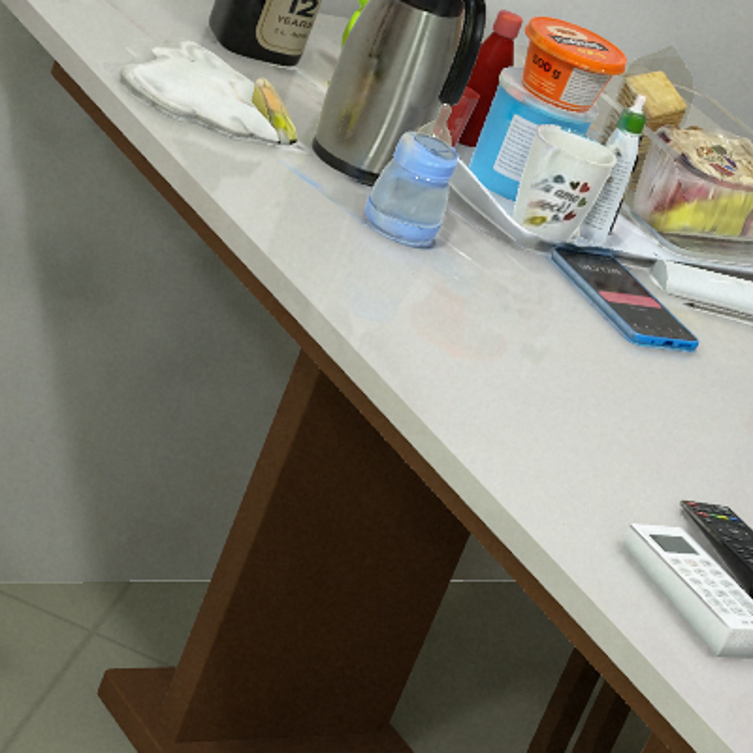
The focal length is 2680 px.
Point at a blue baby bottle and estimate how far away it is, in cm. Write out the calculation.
Location: (394, 191)
Endpoints: (373, 190), (442, 217)
Size in pixels = √((442 − 373)² + (217 − 190)²) = 74 px
Physical size ≈ 7.0 cm
Depth = focal length × physical size ÷ size in pixels = 2680 × 7.0 ÷ 74 = 253.5 cm
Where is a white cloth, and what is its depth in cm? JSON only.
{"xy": [224, 108], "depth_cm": 257.8}
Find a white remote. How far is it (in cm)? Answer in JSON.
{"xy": [706, 584], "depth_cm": 204.3}
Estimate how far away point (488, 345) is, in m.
2.37
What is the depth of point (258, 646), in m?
3.00
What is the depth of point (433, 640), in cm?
351.9
